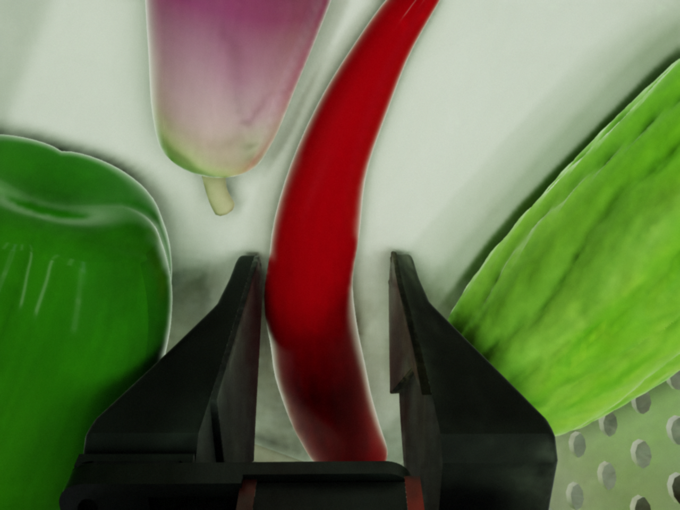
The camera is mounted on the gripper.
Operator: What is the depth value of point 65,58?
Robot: approximately 16.1 centimetres
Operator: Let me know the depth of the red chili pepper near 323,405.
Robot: approximately 19.7 centimetres
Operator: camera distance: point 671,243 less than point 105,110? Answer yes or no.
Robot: yes
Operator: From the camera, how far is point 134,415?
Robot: approximately 13.4 centimetres
